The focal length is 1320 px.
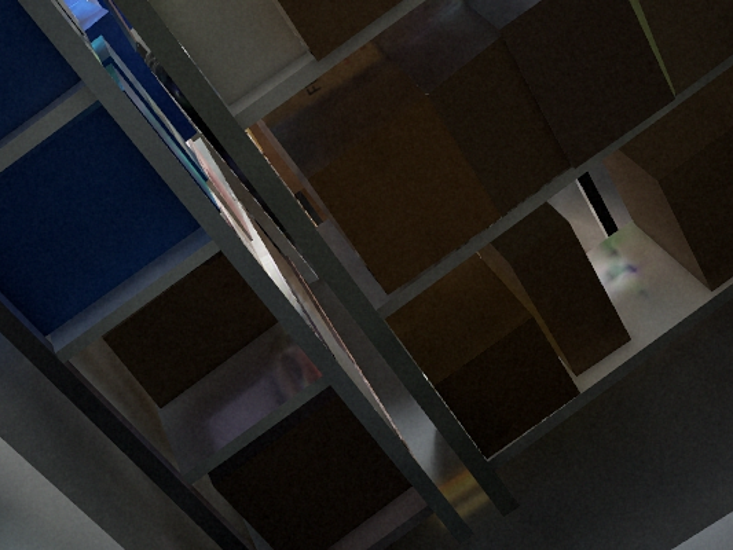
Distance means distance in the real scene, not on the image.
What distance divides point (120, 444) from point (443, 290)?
68.5cm

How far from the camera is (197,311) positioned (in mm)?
2296

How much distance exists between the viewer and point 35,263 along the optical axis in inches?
76.98

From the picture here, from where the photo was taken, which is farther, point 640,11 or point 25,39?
point 640,11

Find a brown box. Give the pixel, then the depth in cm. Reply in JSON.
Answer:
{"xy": [501, 139], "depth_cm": 208.6}

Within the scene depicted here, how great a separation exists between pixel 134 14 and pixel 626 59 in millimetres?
786

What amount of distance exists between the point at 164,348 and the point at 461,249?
55.1 cm

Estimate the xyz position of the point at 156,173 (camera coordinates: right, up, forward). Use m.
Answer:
(-0.310, 0.149, 1.949)

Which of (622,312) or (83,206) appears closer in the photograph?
(83,206)

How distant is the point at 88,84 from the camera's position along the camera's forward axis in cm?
180.6

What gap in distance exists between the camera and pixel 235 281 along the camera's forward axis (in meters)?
2.30

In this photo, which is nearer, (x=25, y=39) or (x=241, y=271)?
(x=25, y=39)

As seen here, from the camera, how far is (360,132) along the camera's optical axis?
6.601 feet

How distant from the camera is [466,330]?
7.754 ft

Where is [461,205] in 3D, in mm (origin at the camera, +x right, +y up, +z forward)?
(153, 112, 2124)

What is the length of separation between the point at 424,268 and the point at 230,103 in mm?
445

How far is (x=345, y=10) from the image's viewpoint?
1.87 m

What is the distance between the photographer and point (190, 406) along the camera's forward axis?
2.33m
